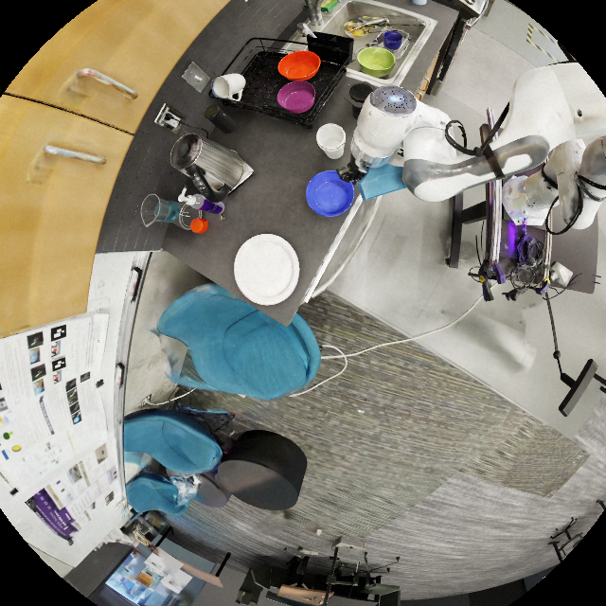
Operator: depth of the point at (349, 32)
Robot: ~62.5 cm.
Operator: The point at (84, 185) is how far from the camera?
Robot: ~25.0 cm.
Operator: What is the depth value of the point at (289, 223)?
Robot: ~75.8 cm.
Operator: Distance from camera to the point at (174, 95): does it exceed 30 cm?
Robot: Yes.
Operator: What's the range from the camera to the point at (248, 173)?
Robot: ~74.1 cm.
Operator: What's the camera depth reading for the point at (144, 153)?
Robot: ~56.1 cm.
